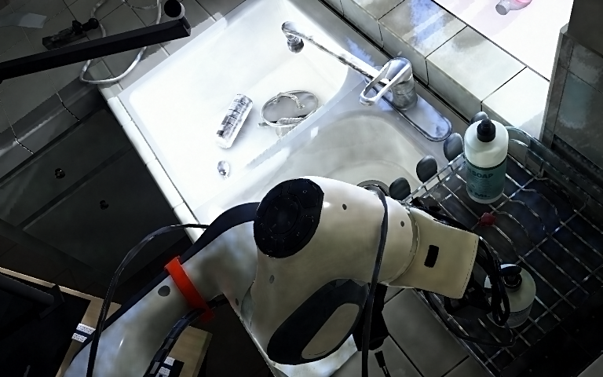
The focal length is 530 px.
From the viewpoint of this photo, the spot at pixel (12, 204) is 5ft away.
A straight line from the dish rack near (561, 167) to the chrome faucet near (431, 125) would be 1ft long.
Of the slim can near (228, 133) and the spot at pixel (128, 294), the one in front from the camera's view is the spot at pixel (128, 294).
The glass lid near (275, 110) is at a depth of 5ft.
